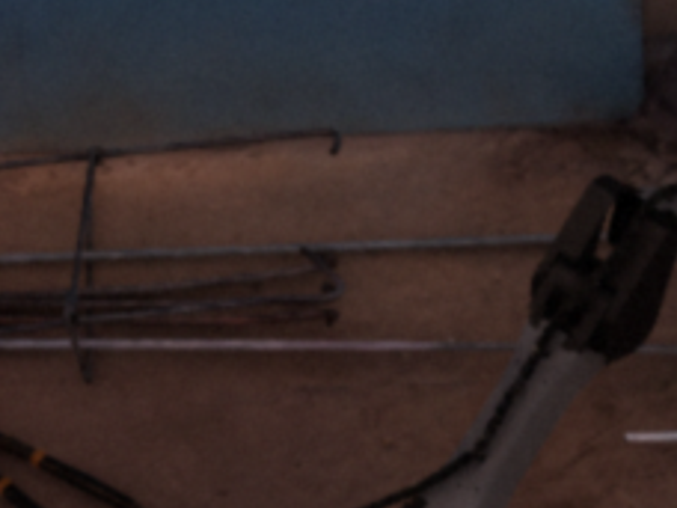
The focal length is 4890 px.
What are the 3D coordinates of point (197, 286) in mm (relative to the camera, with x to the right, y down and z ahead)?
(-131, 30, 4535)

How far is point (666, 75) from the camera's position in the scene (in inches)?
181.32

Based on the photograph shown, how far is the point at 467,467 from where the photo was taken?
13.402 ft

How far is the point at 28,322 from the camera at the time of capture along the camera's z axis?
4507 mm

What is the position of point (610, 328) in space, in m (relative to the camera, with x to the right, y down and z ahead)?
(0.225, 0.061, 4.044)

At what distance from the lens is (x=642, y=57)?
4647mm

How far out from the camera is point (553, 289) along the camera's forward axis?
408.0 cm

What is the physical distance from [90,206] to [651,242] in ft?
2.525

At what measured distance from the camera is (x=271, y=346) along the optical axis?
175.60 inches

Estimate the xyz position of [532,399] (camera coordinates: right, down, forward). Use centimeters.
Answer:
(16.2, 12.1, 407.1)

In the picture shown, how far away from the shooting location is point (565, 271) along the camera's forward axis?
4078 mm

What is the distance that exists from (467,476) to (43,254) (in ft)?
2.134

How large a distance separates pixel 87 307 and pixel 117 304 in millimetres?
28

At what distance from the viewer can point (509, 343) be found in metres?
4.438

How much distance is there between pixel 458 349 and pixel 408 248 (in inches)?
6.04

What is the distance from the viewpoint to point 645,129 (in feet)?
15.233
